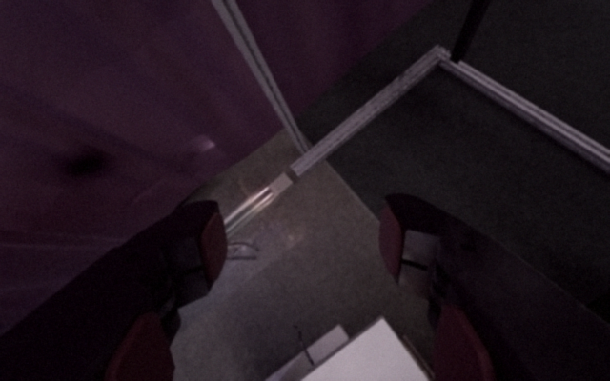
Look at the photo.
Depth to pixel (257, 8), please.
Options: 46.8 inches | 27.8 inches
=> 27.8 inches
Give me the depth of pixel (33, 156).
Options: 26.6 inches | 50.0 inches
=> 26.6 inches
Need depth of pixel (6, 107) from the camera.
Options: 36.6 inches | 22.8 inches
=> 22.8 inches
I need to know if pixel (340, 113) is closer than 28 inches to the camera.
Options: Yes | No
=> No
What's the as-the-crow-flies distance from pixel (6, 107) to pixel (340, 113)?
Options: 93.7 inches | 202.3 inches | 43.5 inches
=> 43.5 inches
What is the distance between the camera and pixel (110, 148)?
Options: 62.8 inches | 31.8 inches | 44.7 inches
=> 31.8 inches
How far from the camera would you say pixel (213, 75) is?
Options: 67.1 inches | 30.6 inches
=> 30.6 inches
